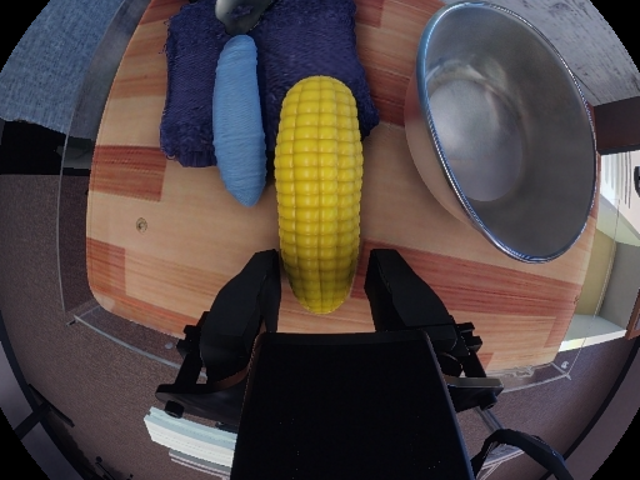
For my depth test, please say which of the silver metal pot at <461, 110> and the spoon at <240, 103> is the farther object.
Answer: The silver metal pot.
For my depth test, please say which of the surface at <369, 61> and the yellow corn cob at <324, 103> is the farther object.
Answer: The surface at <369, 61>.
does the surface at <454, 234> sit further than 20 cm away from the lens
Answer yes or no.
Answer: No.
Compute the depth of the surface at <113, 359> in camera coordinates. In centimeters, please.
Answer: ~70.2 cm.
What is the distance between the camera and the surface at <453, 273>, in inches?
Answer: ~4.8 in.
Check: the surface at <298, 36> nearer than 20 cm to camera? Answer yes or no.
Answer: Yes.
